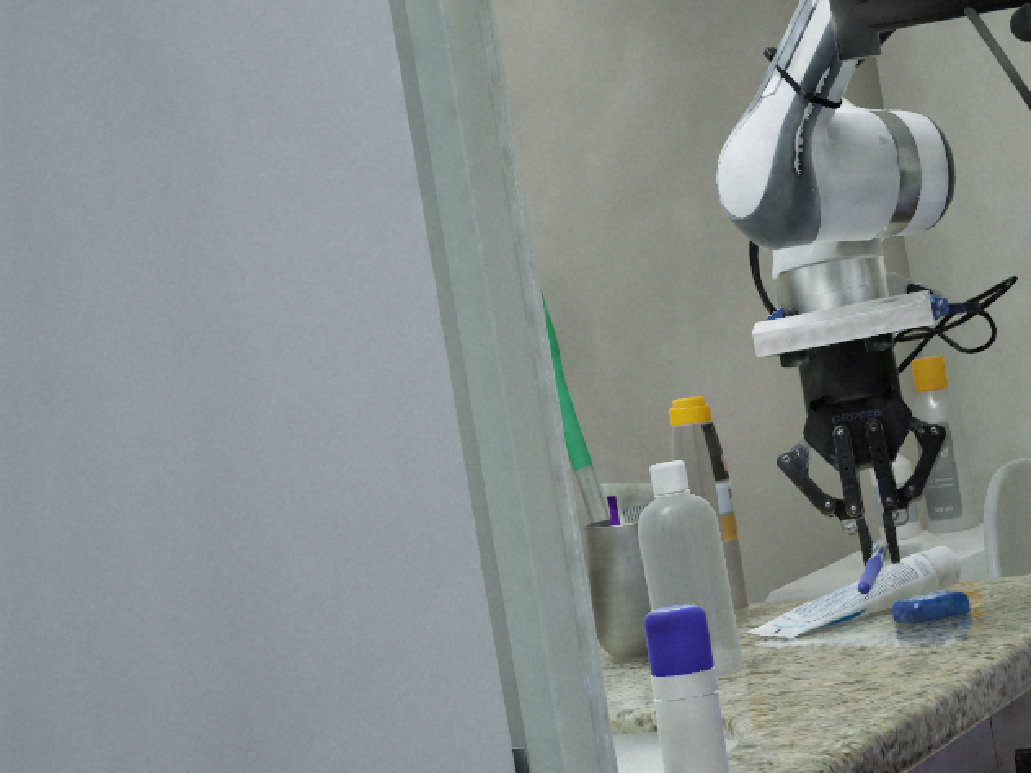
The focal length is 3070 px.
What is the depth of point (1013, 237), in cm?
376.0
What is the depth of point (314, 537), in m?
1.211
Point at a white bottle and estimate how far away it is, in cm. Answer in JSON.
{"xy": [684, 744], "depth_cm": 170.3}
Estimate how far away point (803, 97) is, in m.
2.165
